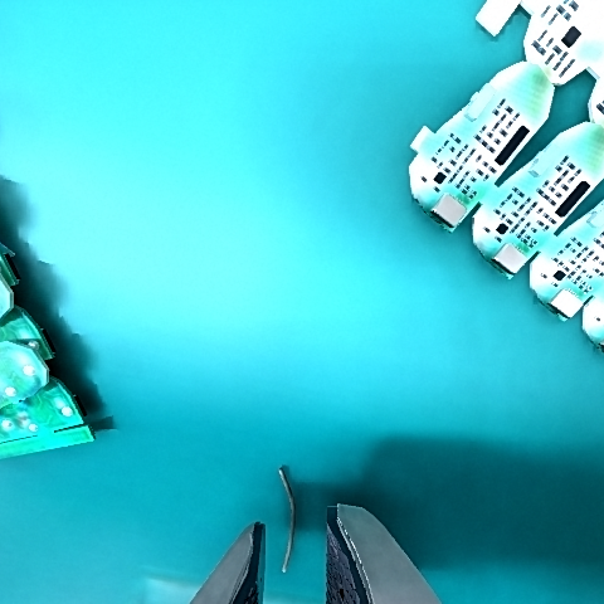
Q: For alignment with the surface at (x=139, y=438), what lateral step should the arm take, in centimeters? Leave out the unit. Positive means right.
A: -5.0
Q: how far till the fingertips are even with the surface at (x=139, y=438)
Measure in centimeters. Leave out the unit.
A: 0.6
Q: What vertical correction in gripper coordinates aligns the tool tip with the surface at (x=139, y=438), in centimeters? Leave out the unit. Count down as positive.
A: -2.7
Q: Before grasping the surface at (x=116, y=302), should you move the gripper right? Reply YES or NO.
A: NO
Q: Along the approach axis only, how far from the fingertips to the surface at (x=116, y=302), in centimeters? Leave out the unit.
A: 0.6
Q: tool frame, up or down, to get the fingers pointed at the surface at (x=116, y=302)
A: up
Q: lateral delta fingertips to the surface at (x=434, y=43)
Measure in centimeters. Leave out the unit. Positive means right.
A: 3.3
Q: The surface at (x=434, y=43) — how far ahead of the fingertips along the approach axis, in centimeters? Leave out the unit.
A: 0.7
